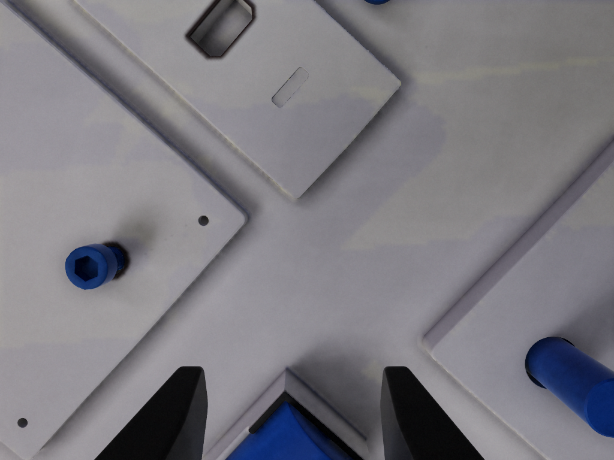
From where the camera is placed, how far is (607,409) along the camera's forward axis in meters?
0.139

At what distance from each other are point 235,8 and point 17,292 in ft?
0.385

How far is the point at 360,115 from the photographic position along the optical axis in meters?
0.172

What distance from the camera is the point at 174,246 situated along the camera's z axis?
0.176 m

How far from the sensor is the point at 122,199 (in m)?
0.174

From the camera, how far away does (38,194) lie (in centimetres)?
17.4

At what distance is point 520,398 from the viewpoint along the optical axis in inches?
6.91

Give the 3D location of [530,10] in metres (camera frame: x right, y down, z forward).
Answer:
(0.073, -0.072, 0.178)

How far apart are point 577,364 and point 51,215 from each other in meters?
0.164

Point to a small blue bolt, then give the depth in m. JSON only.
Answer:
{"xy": [87, 275], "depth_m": 0.161}

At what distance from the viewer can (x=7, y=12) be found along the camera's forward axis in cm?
16.9

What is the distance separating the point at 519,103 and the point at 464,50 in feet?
0.083

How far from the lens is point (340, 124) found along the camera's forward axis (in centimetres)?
17.2

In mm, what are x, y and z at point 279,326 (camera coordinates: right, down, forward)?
(-9, 33, 187)

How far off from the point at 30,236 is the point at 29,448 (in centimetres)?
7.2
